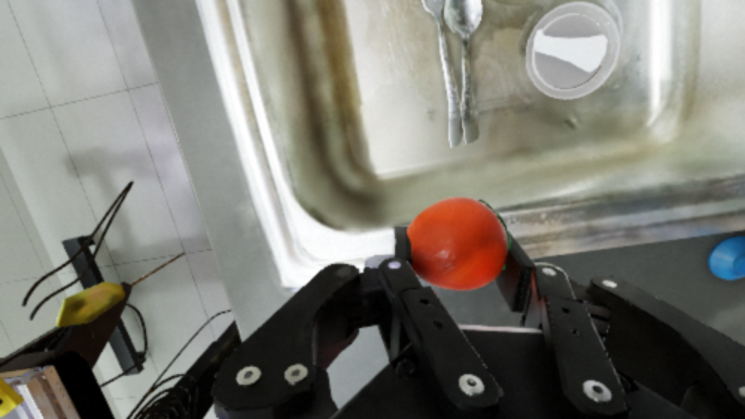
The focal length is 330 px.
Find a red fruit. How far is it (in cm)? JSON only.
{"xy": [455, 257], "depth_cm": 13.2}
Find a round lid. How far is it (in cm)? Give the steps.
Pixel: (563, 76)
Endpoints: (552, 10), (592, 90)
Span in pixels = sqrt((592 - 552)**2 + (90 - 10)**2) = 89 px
True span ~ 8.8 cm
Depth = focal length * true span / span in pixels = 330 * 8.8 / 89 = 32.6 cm
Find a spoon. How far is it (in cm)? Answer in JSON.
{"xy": [465, 17], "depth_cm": 33.3}
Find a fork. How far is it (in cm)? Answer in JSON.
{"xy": [429, 2], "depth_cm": 33.0}
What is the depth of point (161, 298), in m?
1.295
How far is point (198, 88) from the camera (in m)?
0.243
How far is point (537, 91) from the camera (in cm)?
34.2
